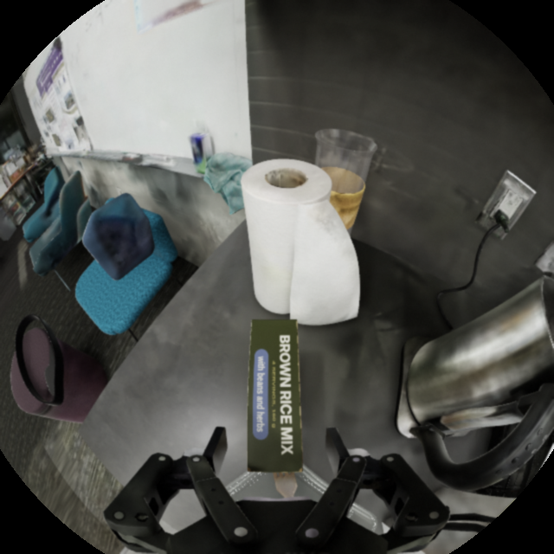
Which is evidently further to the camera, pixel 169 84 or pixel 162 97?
pixel 162 97

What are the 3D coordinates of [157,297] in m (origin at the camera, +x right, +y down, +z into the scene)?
(-0.795, 0.135, 1.342)

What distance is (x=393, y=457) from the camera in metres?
0.083

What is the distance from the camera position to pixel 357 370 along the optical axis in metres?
0.294

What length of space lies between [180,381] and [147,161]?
93.3 cm

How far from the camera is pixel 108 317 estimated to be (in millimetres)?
764

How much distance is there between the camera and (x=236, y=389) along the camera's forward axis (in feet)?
0.920

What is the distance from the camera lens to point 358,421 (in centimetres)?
25.1

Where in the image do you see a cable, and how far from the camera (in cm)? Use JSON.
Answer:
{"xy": [440, 309], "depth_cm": 34.1}

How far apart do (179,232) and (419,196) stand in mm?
1255

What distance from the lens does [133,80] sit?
1.584 feet

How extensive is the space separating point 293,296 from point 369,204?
0.749 ft

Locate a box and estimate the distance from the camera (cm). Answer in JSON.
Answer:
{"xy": [281, 390], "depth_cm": 12.7}

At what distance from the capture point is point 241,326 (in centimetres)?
33.5

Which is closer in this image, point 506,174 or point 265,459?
point 265,459

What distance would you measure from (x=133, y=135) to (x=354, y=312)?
111.2 centimetres

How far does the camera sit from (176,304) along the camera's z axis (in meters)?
0.355

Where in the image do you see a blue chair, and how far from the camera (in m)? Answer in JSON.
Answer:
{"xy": [124, 254], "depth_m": 0.617}

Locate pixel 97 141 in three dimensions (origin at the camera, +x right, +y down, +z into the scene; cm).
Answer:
(-111.8, -84.3, 89.7)

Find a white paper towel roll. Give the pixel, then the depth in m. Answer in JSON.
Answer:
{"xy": [280, 200], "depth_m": 0.181}

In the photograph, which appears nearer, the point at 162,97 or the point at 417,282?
the point at 417,282
